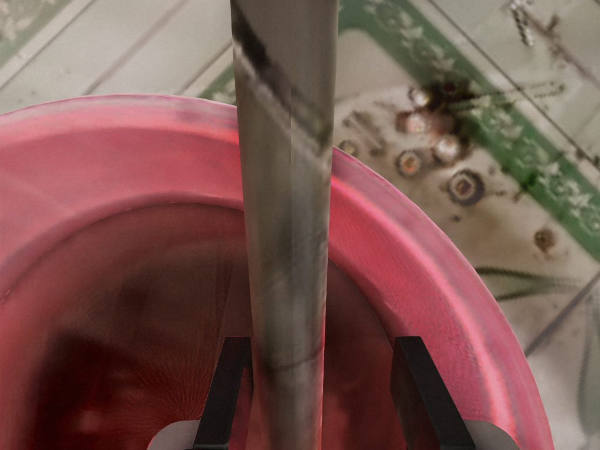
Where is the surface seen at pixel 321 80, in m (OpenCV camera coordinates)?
(0.005, -0.036, 0.085)

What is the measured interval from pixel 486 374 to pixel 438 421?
0.167 ft

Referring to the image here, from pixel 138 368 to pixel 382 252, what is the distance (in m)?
0.132

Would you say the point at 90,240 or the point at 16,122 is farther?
the point at 90,240

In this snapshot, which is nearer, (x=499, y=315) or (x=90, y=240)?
(x=499, y=315)

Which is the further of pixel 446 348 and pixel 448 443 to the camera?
pixel 446 348

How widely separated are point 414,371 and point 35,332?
0.586 ft

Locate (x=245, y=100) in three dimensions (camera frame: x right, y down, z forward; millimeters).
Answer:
(-14, -32, 87)

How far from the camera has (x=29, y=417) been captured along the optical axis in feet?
0.549

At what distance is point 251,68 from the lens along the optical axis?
0.082 m

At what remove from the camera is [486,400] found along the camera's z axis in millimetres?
122

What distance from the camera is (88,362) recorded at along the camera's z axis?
0.551ft

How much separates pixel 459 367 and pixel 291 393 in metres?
0.065

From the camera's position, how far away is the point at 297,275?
10.1 centimetres

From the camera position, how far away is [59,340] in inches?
6.62

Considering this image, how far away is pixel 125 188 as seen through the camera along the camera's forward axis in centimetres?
15.2

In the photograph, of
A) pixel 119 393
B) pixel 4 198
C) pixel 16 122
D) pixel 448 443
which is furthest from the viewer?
pixel 119 393

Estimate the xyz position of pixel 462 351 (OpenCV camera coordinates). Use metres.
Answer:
(0.059, 0.046, 0.124)

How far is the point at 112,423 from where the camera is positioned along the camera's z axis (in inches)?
6.60

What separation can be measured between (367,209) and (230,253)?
0.081 m

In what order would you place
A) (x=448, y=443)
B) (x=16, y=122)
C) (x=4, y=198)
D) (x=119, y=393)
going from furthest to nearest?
1. (x=119, y=393)
2. (x=4, y=198)
3. (x=16, y=122)
4. (x=448, y=443)

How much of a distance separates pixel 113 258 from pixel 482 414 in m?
0.174

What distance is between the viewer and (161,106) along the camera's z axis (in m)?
0.111
